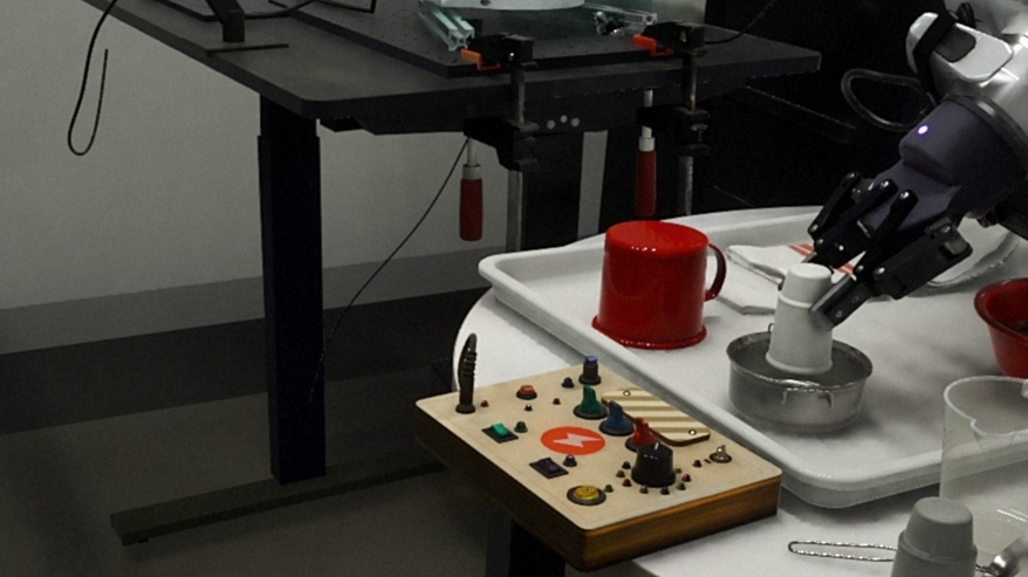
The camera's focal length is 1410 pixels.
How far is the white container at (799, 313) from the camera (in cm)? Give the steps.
Real size: about 7.6 cm
Endpoints: (799, 263), (799, 374)
Size in the image = 374 - 263 = 111 px
Depth = focal length * real size / size in the image = 1410 * 7.6 / 111 = 96.5 cm
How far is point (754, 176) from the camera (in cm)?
284.2
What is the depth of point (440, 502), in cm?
238.9
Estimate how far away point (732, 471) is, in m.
0.846
